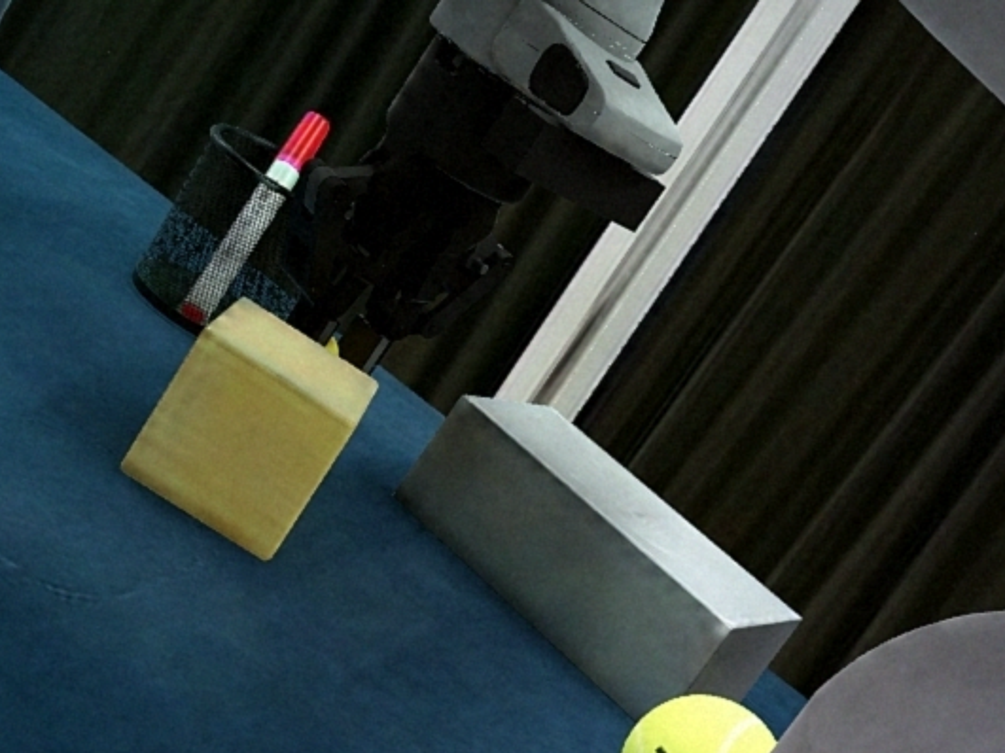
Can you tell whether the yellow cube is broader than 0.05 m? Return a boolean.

true

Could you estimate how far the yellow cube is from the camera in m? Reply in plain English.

Its depth is about 0.679 m.

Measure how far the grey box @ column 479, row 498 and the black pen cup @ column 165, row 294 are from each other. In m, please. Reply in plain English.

approx 0.217 m

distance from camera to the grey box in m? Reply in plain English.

About 0.820 m.

